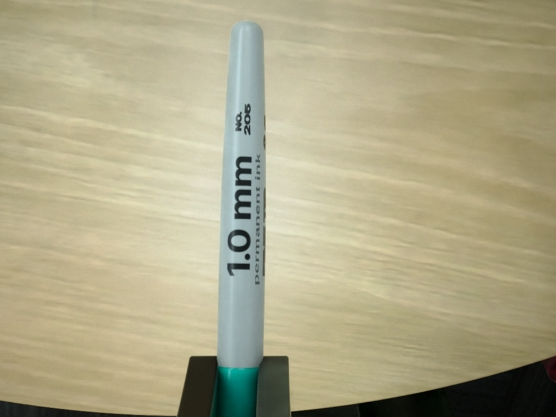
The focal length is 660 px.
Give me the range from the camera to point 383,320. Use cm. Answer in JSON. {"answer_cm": 31.8}
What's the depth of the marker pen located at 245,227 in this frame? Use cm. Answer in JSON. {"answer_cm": 15.8}
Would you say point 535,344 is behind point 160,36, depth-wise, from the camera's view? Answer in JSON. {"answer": true}
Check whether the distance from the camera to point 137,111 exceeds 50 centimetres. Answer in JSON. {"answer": false}
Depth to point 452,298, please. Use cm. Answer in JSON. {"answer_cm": 31.3}
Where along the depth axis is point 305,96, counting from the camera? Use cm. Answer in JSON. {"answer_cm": 27.3}
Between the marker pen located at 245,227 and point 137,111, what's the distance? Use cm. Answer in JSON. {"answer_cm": 13.6}
